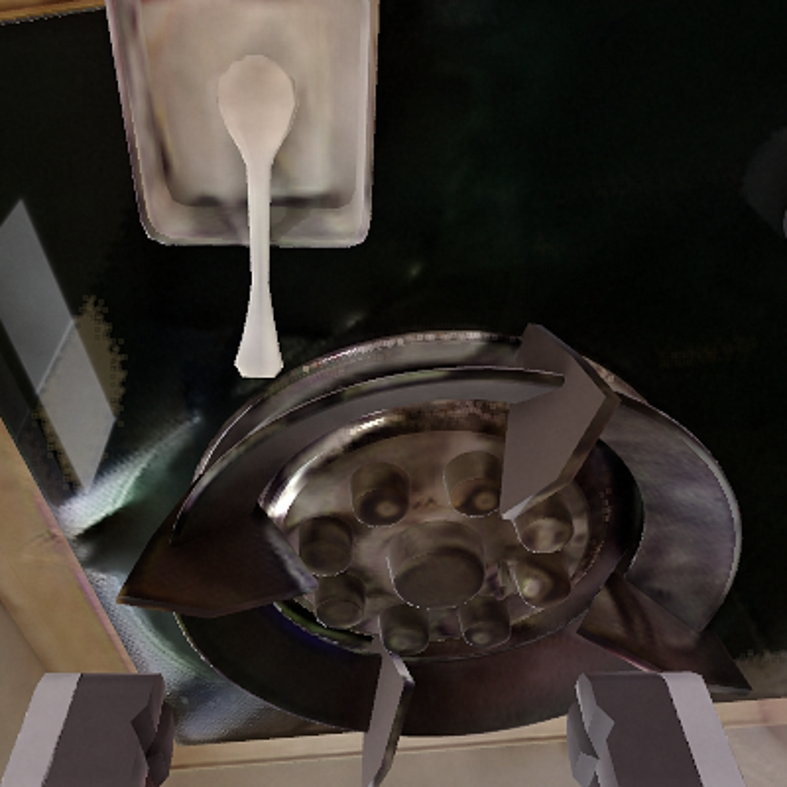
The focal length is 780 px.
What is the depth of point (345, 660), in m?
0.397
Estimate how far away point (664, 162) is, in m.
0.262
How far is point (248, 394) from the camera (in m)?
0.321
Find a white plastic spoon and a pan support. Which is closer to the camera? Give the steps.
White plastic spoon: pixel (252, 115), depth: about 21.9 cm
Pan support: pixel (697, 540), depth: about 32.5 cm
Depths: 21.9 < 32.5
Answer: white plastic spoon
